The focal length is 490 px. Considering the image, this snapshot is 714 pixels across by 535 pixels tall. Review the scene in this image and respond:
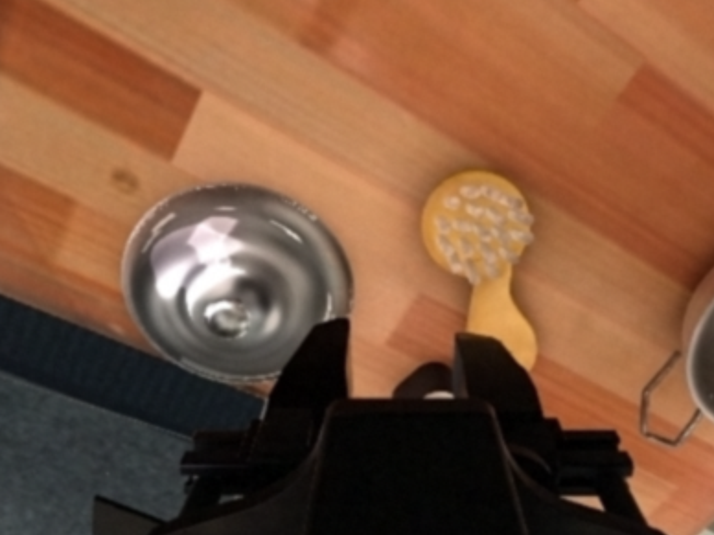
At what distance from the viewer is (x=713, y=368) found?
0.206 metres

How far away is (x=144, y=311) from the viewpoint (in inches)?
7.73

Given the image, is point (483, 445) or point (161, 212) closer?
point (483, 445)

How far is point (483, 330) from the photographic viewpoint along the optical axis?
7.82 inches

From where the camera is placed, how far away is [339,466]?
71mm

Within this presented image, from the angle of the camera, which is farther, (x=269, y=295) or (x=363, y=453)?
(x=269, y=295)

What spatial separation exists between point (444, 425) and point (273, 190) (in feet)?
0.415

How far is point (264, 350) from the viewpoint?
0.656ft

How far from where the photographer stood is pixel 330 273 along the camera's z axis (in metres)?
0.189

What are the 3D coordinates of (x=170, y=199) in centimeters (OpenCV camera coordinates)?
(-6.8, -2.5, 18.4)

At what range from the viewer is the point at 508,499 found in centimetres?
6.4

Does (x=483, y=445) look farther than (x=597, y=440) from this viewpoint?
No

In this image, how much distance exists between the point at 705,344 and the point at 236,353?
0.658 feet

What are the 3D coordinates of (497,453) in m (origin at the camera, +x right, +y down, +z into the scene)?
(0.020, 0.027, 0.071)

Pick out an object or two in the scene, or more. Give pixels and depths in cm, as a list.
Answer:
- yellow brush [466, 238]: 17.4 cm
- silver pot lid [271, 260]: 18.3 cm

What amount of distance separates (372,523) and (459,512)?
0.036 ft

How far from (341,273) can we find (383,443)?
0.399ft

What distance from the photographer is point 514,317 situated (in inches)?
7.73
